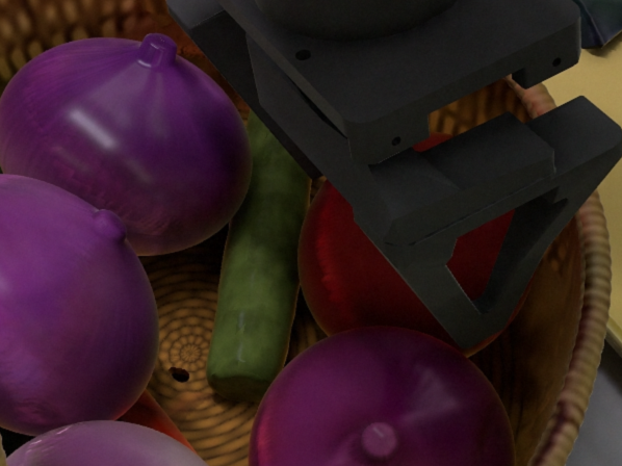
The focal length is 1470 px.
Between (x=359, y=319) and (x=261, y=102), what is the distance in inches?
3.25

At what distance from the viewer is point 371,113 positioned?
0.33m

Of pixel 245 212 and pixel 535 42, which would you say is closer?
pixel 535 42

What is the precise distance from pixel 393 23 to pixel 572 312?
0.388ft

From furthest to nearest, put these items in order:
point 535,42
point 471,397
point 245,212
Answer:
point 245,212 → point 471,397 → point 535,42

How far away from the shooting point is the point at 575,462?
0.46 metres

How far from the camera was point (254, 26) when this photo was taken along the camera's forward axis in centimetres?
36.3

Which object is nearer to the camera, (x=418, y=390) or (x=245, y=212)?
(x=418, y=390)

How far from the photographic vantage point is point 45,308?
0.38 metres

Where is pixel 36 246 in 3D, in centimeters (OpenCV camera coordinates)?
(-7.2, 0.3, 38.5)

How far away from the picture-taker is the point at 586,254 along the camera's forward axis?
0.40 m

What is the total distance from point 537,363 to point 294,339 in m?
0.08

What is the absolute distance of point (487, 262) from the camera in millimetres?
425

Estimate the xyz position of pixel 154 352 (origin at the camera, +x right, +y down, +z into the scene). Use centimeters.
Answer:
(-4.4, 3.3, 41.2)

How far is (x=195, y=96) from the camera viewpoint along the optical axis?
45.6 cm

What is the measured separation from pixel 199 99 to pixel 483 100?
0.09 metres

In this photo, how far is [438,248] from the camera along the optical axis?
13.66 inches

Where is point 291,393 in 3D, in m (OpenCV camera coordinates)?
(-0.005, 0.044, 0.404)

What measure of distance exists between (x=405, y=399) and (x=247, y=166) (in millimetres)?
110

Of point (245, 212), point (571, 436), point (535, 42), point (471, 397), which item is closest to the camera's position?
point (535, 42)

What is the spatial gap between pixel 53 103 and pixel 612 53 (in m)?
0.22

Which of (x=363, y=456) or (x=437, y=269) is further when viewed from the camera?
(x=363, y=456)

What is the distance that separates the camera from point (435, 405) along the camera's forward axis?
1.296 ft
